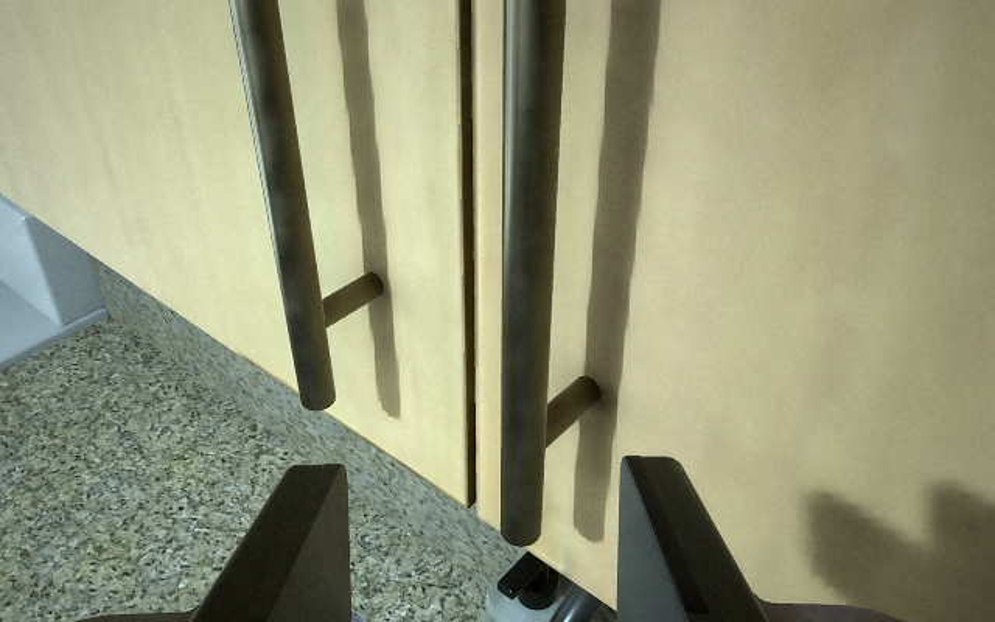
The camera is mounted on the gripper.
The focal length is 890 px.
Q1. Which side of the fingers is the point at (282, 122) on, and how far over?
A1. 5.6 cm left

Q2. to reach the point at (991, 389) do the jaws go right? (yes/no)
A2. Yes

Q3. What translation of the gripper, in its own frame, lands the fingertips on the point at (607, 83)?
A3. 2.6 cm right, 5.7 cm up, 11.5 cm forward

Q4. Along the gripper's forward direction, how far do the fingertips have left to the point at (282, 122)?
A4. 15.0 cm

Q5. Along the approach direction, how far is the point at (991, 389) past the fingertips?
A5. 7.7 cm

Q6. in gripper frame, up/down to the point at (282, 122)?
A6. 4.9 cm up

